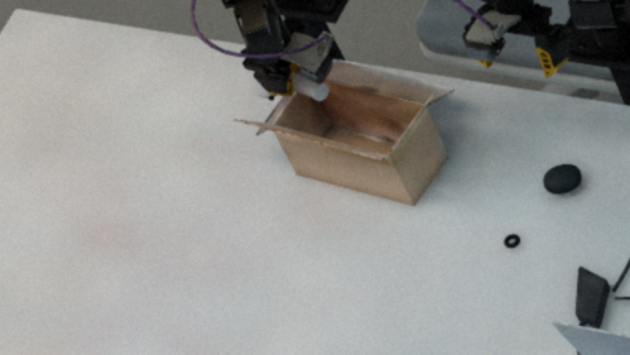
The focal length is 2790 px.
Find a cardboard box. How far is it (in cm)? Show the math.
Pixel: (386, 129)
Opposite edges: (274, 107), (445, 150)
Apparent size = √((445 - 274)² + (150 - 107)²) = 176 px
Real size ≈ 28.3 cm
Depth = focal length · real size / apparent size = 2790 · 28.3 / 176 = 448.6 cm
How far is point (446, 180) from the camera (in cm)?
437.6
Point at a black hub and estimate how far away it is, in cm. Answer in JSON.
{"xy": [594, 305], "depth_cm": 408.1}
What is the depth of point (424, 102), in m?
4.333
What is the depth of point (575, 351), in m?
4.070
